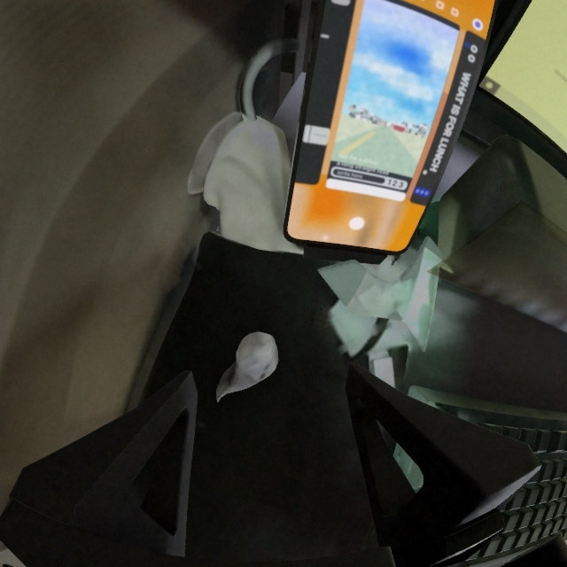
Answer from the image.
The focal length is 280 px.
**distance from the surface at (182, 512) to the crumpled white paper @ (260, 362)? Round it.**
I get 0.08 metres.

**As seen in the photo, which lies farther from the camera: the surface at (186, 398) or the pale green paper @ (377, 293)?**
That's the pale green paper @ (377, 293).

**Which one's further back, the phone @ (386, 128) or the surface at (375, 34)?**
It would be the phone @ (386, 128).

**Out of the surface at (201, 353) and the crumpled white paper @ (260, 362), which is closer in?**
The crumpled white paper @ (260, 362) is the nearer one.

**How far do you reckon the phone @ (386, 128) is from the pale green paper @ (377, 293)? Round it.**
Around 0.09 metres.

